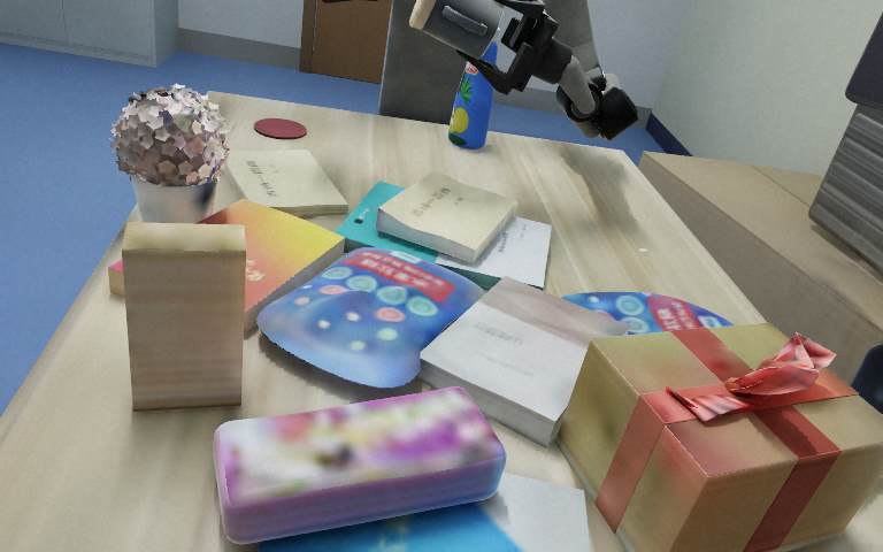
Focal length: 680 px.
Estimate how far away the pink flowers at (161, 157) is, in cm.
72.9
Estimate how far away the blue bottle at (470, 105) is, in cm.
126.8
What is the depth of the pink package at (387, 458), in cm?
50.2
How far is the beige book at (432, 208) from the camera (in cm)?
92.3
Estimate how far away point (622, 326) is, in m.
0.78
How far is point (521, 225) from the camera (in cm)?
98.8
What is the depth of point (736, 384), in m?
0.54
